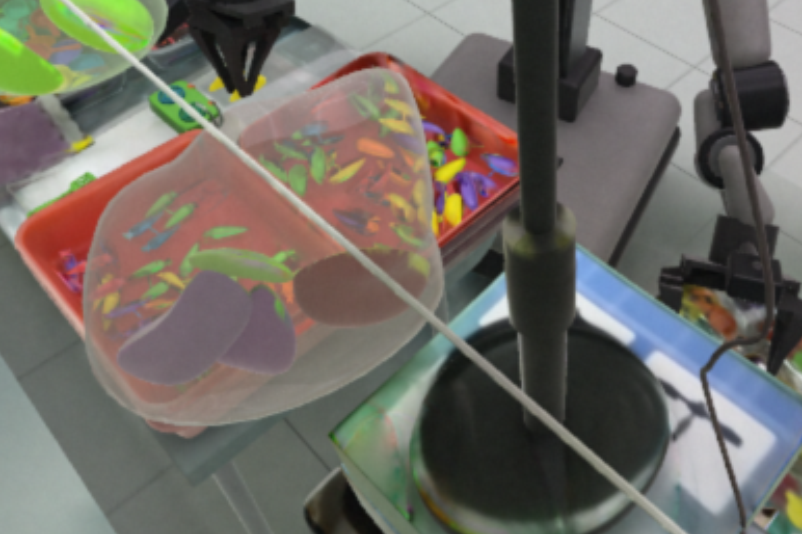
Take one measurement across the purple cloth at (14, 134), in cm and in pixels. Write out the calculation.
Physical size ≈ 8.5 cm
Edge pixels: (12, 106), (18, 180)
Size in the image = √((18 − 12)² + (180 − 106)²) = 74 px
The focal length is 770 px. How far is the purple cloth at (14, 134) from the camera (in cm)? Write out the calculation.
Distance = focal length × physical size / size in the image = 770 × 8.5 / 74 = 88.4 cm
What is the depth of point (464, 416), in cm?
40.9
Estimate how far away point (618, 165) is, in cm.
132.4
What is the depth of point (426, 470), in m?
0.391
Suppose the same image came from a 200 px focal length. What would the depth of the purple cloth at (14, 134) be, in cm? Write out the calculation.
Distance = focal length × physical size / size in the image = 200 × 8.5 / 74 = 23.0 cm
